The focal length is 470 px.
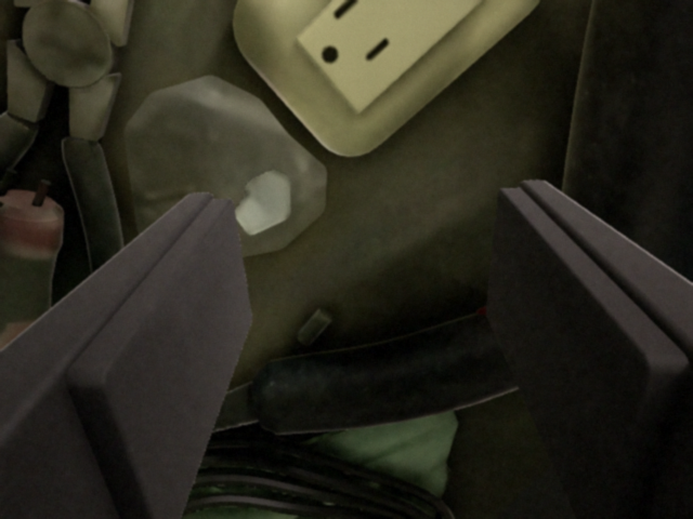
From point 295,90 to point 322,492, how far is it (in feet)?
0.658

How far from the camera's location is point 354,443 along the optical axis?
0.250 meters

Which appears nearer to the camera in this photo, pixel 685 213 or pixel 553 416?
pixel 553 416

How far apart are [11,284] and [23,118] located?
57 millimetres

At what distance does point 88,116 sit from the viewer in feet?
0.506

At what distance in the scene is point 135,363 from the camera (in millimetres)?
40

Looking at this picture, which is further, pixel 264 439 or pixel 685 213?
pixel 264 439

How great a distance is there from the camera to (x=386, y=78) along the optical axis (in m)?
0.142

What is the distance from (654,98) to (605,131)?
0.017m

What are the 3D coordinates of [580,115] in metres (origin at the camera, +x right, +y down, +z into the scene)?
(0.077, -0.048, 0.155)

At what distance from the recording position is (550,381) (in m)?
0.052

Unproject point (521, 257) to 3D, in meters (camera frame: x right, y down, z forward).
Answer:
(0.022, 0.000, 0.060)

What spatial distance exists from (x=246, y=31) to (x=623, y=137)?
116 mm

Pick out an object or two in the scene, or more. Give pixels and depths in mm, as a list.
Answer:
- plastic offcut [312, 328]: 210 mm
- coiled black power cord [355, 494]: 249 mm

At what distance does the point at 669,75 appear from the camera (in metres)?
0.124

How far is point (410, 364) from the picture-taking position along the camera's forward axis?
0.641 feet

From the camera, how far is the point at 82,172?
0.160 meters

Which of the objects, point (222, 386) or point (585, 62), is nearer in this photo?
point (222, 386)
